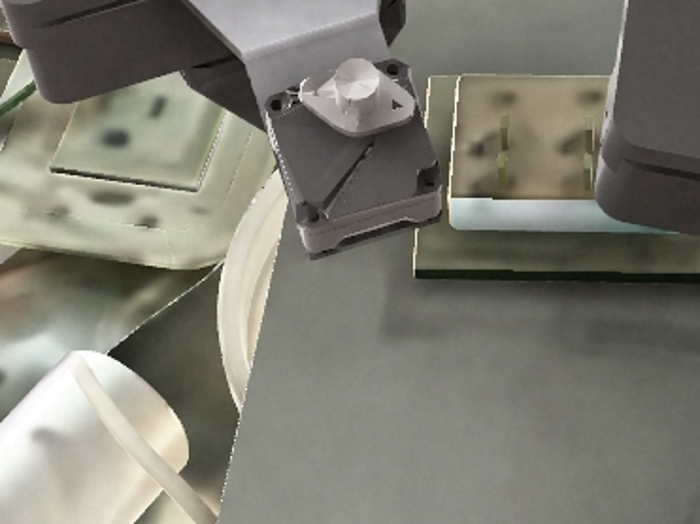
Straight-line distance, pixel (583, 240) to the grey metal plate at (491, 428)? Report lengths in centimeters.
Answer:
Somewhere around 4.8 centimetres.
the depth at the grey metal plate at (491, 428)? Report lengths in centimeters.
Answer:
I'd estimate 72.9 centimetres.
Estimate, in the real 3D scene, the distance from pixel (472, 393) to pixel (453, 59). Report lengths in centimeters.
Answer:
Best guess: 8.9 centimetres.
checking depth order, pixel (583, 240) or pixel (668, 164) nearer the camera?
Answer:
Pixel (668, 164) is closer to the camera.
